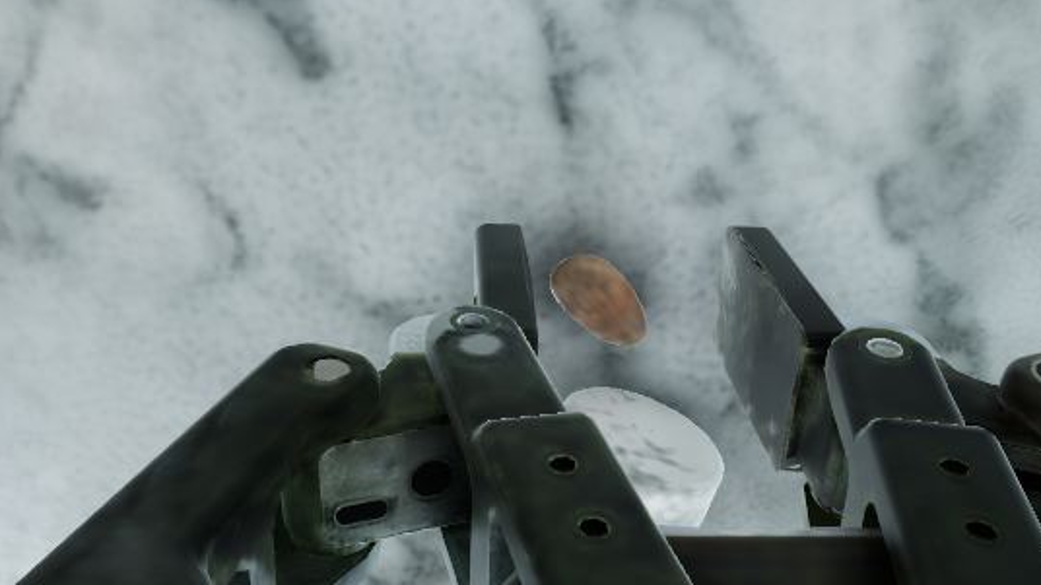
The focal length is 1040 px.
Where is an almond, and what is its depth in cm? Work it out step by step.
Position in the image: (591, 304)
Opposite edges: (578, 323), (624, 278)
Size in pixels = √((624 − 578)² + (323 − 278)²) = 64 px
Actual size ≈ 1.1 cm
Distance from the camera = focal length × actual size / size in pixels = 1040 × 1.1 / 64 = 17.9 cm
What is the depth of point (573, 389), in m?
0.19
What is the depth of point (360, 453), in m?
0.12
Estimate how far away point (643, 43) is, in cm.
16.3
